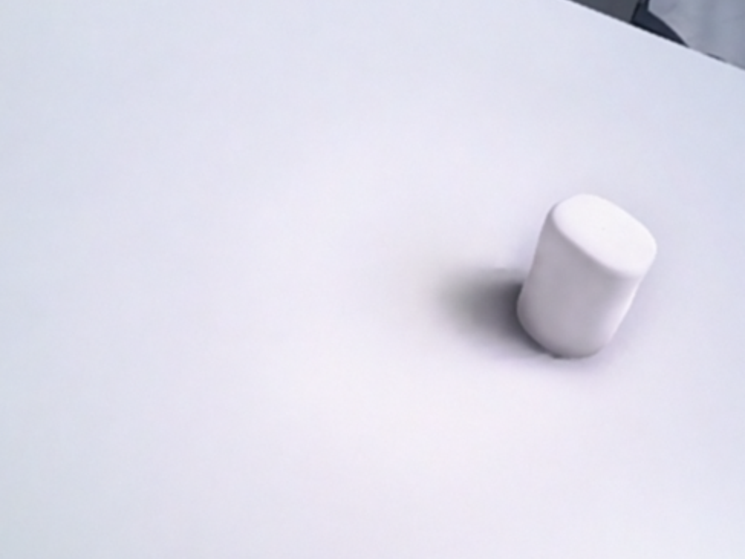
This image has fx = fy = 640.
What would you say the width of the small white cylinder is? Round it.
Answer: about 2 centimeters
How much length does the small white cylinder have? Round it.
Answer: about 3 centimeters
distance from camera to the small white cylinder? Round it.
Answer: about 11 centimeters
